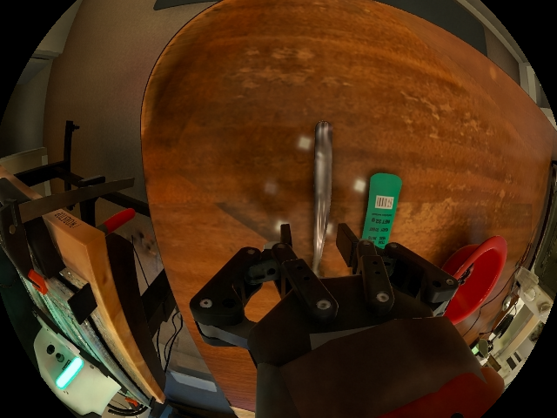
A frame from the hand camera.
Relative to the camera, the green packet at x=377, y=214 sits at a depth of 16.5 centimeters.
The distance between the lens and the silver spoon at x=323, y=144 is 15.3 centimeters.
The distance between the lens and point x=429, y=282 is 7.7 centimeters.
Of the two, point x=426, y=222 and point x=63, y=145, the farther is point x=63, y=145.
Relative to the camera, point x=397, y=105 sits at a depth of 14.0 centimeters.
